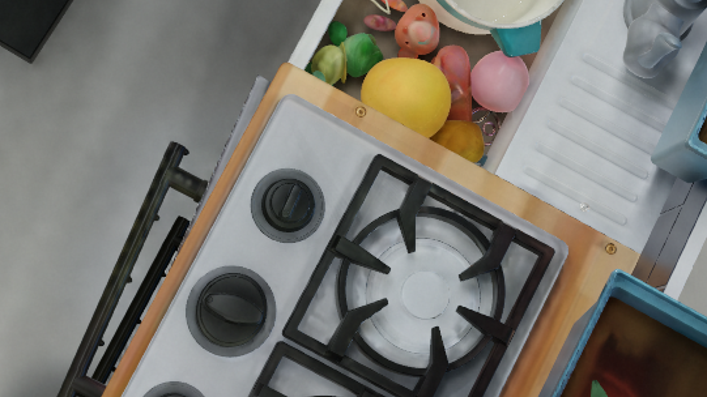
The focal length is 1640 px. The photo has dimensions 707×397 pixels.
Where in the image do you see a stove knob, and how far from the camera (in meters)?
(235, 323), 1.054 meters

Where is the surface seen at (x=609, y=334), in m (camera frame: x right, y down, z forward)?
(0.152, 0.081, 0.974)

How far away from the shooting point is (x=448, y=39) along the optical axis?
1.24 meters

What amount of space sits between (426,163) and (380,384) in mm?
157

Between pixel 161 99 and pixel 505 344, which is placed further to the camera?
pixel 161 99

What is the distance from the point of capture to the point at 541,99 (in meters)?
1.14

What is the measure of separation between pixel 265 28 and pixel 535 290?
2.259 feet

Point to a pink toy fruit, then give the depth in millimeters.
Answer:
[492, 72], 1188 millimeters

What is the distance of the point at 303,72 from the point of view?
44.03 inches

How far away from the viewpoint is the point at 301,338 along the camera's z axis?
3.500 ft

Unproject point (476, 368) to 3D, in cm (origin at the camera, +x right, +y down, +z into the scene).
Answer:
(8.1, 11.3, 109.1)

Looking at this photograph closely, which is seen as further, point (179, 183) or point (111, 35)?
point (111, 35)

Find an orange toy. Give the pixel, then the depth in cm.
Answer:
(418, 29), 118.6 cm

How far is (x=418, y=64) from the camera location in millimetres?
1157

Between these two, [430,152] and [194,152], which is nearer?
[430,152]

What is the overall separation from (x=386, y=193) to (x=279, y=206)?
0.248 feet

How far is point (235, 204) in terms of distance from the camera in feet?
3.56

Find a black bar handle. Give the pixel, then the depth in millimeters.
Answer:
[124,334], 1470 millimeters

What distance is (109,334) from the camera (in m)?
1.64

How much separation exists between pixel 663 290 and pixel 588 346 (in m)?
0.09

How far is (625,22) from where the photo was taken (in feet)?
3.79
